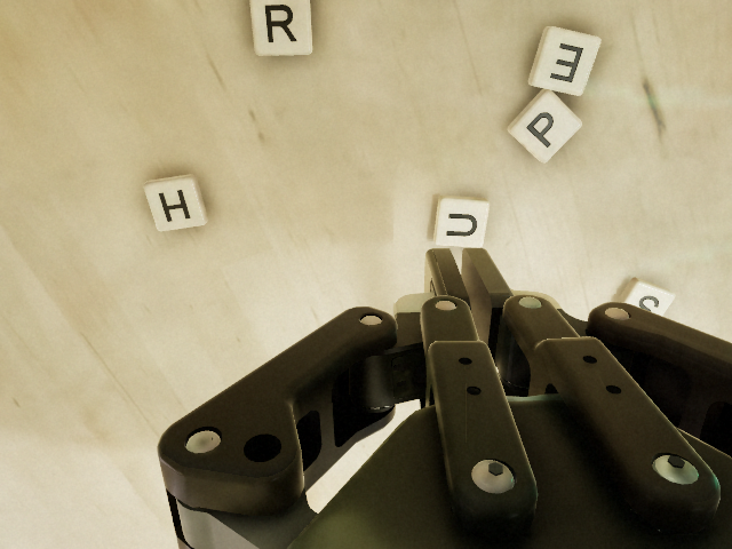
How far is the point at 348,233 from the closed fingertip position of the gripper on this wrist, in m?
0.053

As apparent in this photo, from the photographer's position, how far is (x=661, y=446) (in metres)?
0.078

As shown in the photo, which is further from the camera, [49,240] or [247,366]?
[247,366]

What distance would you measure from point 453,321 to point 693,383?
5.0 cm

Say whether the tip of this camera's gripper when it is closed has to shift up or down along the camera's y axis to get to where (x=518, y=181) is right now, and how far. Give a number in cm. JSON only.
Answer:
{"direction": "up", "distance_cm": 3.6}

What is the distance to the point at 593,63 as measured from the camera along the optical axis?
180 millimetres

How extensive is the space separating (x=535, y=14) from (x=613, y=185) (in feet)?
0.229

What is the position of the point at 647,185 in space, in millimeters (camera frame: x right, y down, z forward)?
(107, -34, 203)

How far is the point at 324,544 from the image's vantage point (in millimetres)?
71

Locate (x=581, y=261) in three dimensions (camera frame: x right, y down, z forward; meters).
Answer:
(0.087, -0.005, 0.216)

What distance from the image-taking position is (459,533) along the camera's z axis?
0.237 ft

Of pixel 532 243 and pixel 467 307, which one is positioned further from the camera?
pixel 532 243

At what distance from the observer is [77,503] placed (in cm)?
26.5

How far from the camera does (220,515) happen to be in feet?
0.274

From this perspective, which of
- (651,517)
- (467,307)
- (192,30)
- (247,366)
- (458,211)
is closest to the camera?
(651,517)

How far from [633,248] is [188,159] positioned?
0.579 ft

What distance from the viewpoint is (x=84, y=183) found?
0.653 feet

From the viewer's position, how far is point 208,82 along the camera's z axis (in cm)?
18.5

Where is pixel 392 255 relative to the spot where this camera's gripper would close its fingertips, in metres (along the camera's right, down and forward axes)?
(-0.017, -0.008, 0.041)

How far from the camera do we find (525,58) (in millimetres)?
184

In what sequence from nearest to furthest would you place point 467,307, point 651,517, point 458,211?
point 651,517
point 467,307
point 458,211

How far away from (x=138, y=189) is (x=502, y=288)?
14.0cm

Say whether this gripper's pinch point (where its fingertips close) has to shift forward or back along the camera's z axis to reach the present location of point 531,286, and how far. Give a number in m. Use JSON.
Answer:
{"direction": "forward", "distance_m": 0.047}

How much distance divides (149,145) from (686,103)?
0.194m

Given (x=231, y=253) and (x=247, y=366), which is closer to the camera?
(x=231, y=253)

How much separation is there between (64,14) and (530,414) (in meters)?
0.188

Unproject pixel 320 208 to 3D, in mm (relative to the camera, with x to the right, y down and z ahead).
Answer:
(-17, -25, 205)
